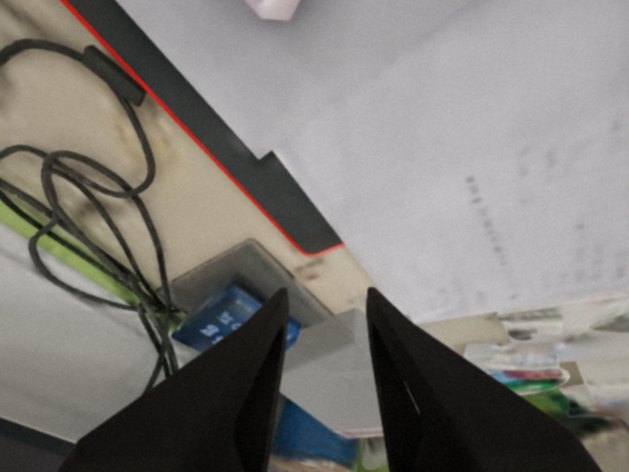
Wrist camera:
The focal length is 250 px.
(1) In terms of distance from the camera, does the spot at pixel (296, 203) exceed the spot at pixel (231, 36)?
1. No
2. Yes
Solution: 2. Yes
(2) Need the farther of the black desk mat at (308, 226) and the spot at pixel (517, 367) from the camera.
1. the spot at pixel (517, 367)
2. the black desk mat at (308, 226)
Solution: 1. the spot at pixel (517, 367)
(3) Do you think the spot at pixel (243, 257) or the small black rectangular block at (92, 62) is closer to the camera?
1. the spot at pixel (243, 257)
2. the small black rectangular block at (92, 62)
Solution: 2. the small black rectangular block at (92, 62)
(4) Estimate how far from the lens the spot at pixel (314, 228) is.
1. 1.7 in
2. 4.8 in
3. 2.9 in
4. 7.9 in
Solution: 4. 7.9 in
